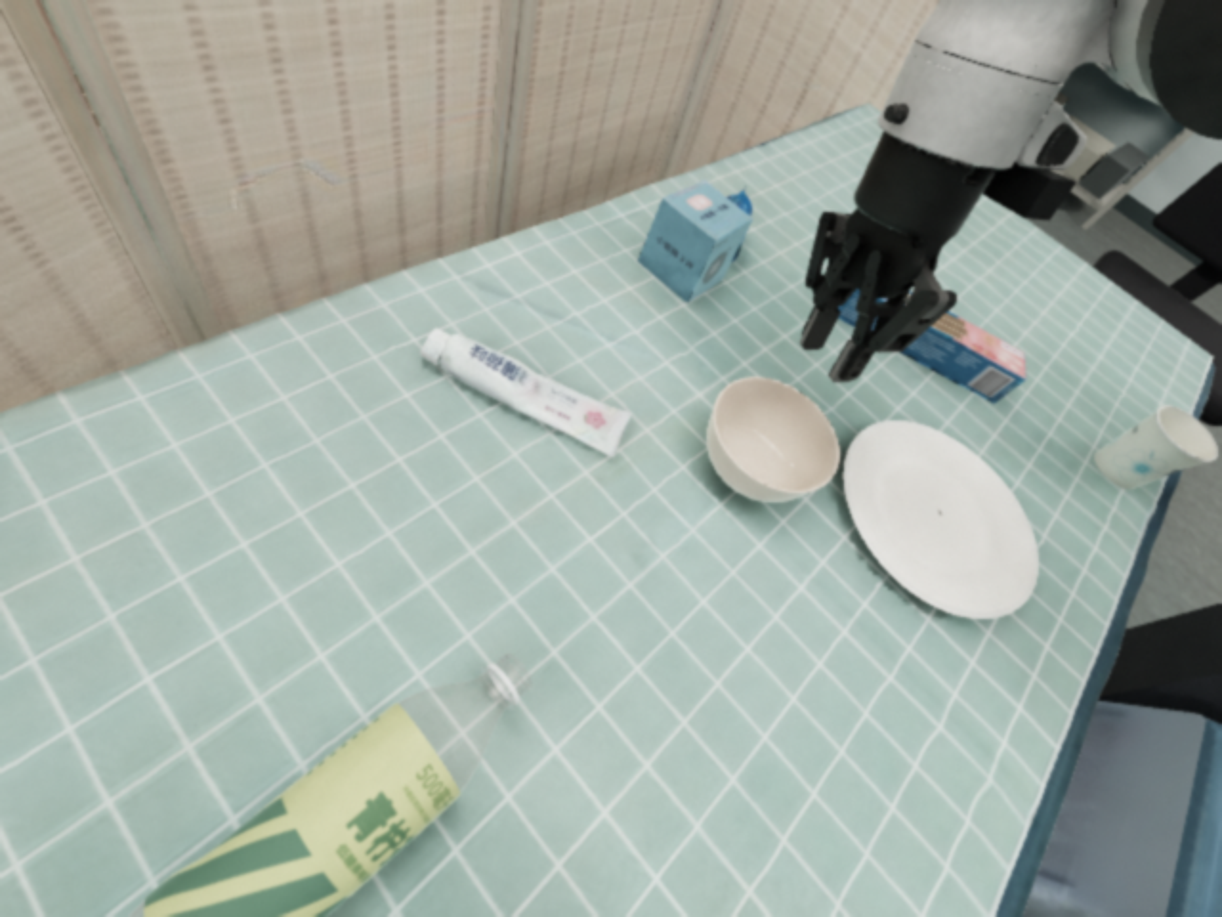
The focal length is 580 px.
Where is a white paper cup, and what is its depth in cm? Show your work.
Pixel: (1156, 453)
Edge pixels: (1143, 419), (1164, 477)
Size in the image = sqrt((1164 - 1143)^2 + (477 - 419)^2) = 62 px
Physical size ≈ 6.6 cm
Distance = focal length * physical size / size in the image = 580 * 6.6 / 62 = 61.7 cm
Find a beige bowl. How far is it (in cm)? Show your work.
Pixel: (781, 425)
Edge pixels: (708, 420), (837, 464)
Size in the image = sqrt((837 - 708)^2 + (464 - 420)^2) = 136 px
Physical size ≈ 12.0 cm
Distance = focal length * physical size / size in the image = 580 * 12.0 / 136 = 51.2 cm
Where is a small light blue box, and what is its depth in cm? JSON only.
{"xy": [705, 224], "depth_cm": 58.2}
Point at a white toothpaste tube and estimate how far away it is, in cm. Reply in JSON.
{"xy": [550, 405], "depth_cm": 50.3}
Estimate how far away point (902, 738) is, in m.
0.44
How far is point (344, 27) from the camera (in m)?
0.63
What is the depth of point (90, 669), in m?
0.34
